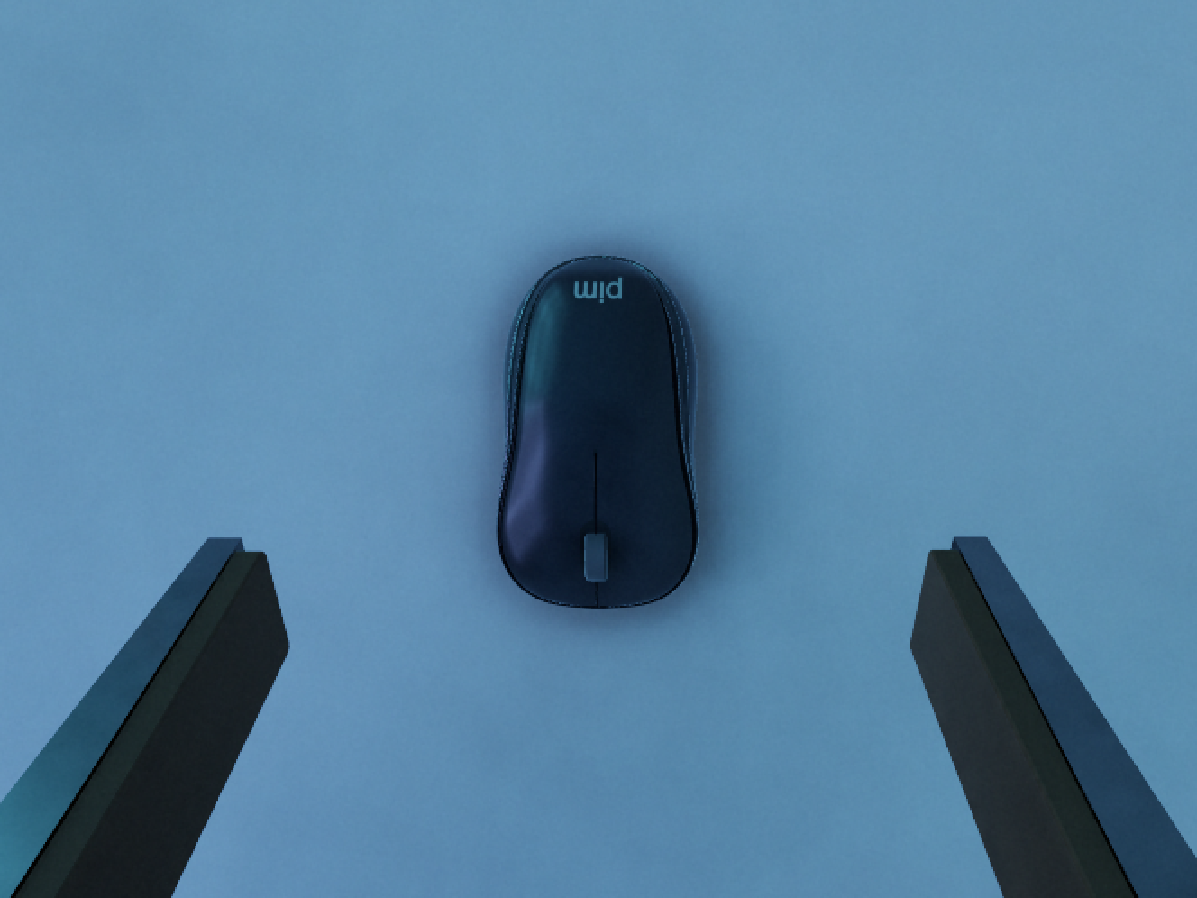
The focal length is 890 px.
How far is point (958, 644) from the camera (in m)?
0.090
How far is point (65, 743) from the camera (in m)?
0.075
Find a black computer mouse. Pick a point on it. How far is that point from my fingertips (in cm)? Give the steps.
Where the fingertips would meet: at (599, 598), depth: about 10.3 cm
Black computer mouse: at (584, 404), depth: about 23.3 cm
Forward = object depth - fingertip depth = 23.3 - 10.3 = 13.0 cm
Right of the fingertips: about -0.9 cm
Down from the fingertips: about -2.7 cm
Distance = sqrt(forward^2 + right^2 + down^2) = sqrt(13.0^2 + (-0.9)^2 + (-2.7)^2) = 13.3 cm
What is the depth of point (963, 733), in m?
0.089
